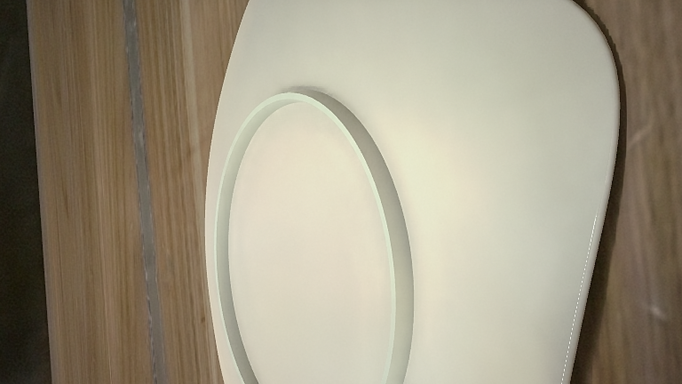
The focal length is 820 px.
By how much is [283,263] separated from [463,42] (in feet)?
0.346

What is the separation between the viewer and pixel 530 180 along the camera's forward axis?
0.657ft

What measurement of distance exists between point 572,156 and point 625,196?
0.051ft

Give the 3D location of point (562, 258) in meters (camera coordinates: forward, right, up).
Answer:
(0.194, 0.053, -0.016)

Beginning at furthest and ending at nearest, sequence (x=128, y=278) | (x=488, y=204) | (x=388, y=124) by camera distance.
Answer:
(x=128, y=278) > (x=388, y=124) > (x=488, y=204)

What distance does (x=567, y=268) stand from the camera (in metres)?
0.193

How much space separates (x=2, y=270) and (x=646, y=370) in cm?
60.2

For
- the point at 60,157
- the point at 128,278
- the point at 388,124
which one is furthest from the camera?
the point at 60,157

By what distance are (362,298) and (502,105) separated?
0.073 m

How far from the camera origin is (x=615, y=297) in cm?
19.6

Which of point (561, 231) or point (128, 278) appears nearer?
point (561, 231)

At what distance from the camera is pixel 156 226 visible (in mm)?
458

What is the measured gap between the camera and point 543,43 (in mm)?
201

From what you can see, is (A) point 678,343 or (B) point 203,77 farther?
(B) point 203,77

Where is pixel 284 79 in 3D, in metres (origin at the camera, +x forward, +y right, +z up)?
(0.283, -0.020, 0.039)

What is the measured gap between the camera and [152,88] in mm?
454

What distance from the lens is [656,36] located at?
0.603 feet

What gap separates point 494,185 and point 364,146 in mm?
45

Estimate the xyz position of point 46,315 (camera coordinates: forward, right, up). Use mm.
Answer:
(696, -251, -105)

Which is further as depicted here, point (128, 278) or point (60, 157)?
point (60, 157)

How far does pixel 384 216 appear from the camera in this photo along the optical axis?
22.6cm

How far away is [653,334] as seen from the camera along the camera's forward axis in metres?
0.188

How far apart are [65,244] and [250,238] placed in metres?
0.371
